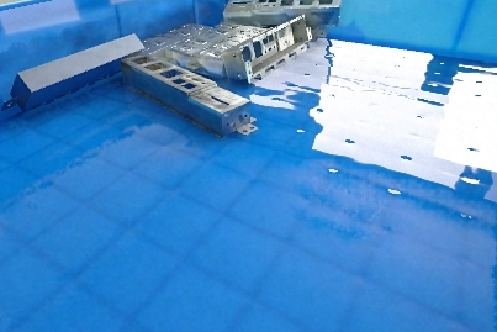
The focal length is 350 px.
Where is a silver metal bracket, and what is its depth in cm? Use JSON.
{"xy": [35, 95], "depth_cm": 24.8}
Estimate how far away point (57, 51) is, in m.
0.28
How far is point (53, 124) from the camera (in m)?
0.25
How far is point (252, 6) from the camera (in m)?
0.40
